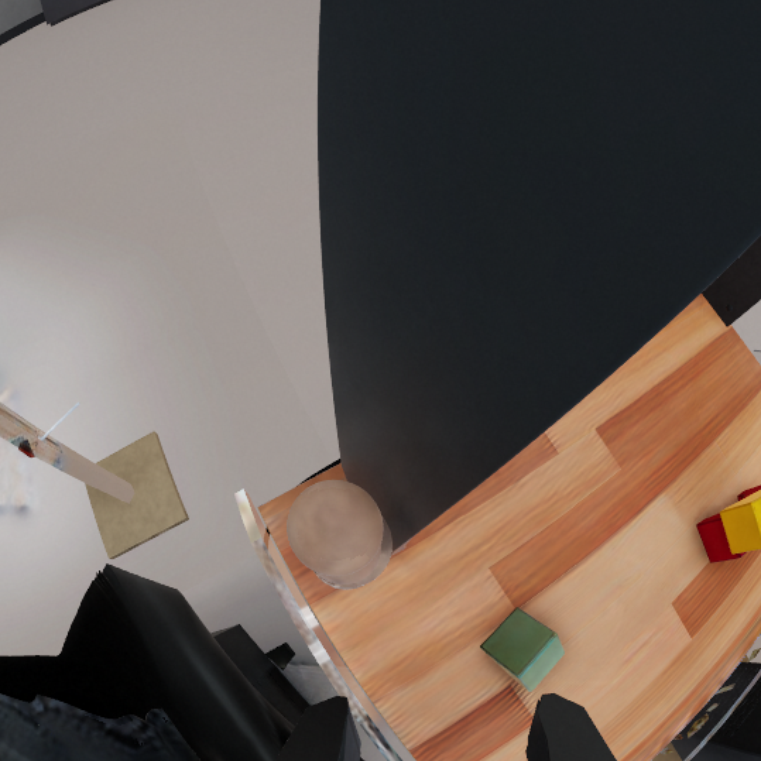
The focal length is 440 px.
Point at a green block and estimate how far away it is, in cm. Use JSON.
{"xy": [525, 654], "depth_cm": 19.3}
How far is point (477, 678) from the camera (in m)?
0.20
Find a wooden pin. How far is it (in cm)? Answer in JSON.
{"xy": [328, 540], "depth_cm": 7.8}
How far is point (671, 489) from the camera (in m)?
0.26
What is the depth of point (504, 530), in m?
0.23
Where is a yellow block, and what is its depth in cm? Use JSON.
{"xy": [754, 530], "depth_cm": 20.0}
